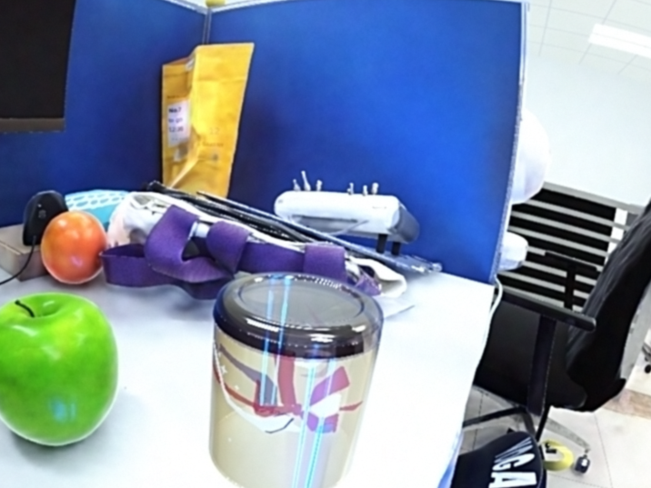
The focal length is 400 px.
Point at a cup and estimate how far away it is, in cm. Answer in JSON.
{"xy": [323, 331], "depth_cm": 14.5}
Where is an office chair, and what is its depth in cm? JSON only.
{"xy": [565, 362], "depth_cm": 88.1}
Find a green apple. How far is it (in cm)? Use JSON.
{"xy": [35, 372], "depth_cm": 15.5}
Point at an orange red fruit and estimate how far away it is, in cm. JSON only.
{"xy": [82, 235], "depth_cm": 37.2}
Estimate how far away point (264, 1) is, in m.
0.62
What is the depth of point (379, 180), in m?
0.60
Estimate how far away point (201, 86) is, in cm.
58.2
